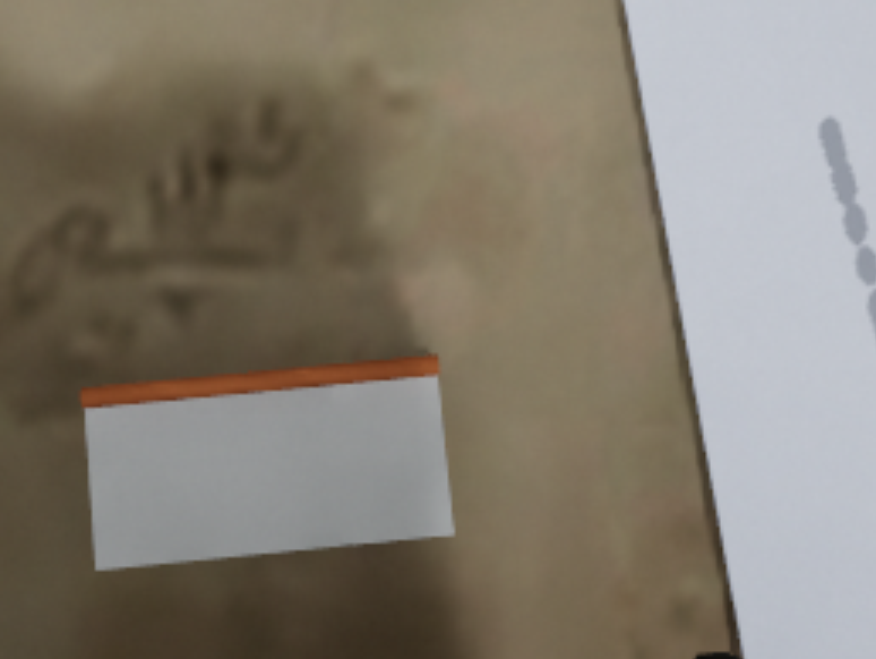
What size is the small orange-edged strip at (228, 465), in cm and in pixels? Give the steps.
Real size ~ 4.0 cm
Edges: (88, 479), (444, 445)
Size in the image = sqrt((444 - 88)**2 + (479 - 445)**2) = 358 px
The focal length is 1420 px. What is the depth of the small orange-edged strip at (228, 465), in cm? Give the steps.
Depth = focal length * real size / size in the image = 1420 * 4.0 / 358 = 15.9 cm
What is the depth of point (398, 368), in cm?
15.9
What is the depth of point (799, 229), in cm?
16.4
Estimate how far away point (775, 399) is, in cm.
16.1
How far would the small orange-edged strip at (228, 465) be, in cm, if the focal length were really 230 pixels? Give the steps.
Depth = focal length * real size / size in the image = 230 * 4.0 / 358 = 2.6 cm
